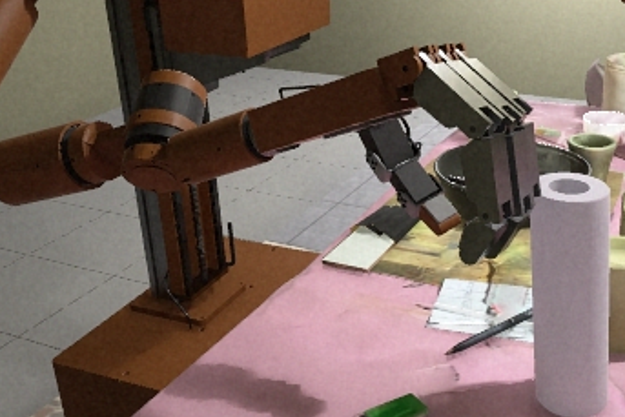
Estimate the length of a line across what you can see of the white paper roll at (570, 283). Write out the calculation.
Physical size: about 22.9 cm
Edge pixels: (570, 172), (570, 416)
Apparent size = 416 - 172 = 244 px
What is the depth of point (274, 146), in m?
0.62
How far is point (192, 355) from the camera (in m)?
1.51
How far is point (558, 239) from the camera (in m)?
0.68
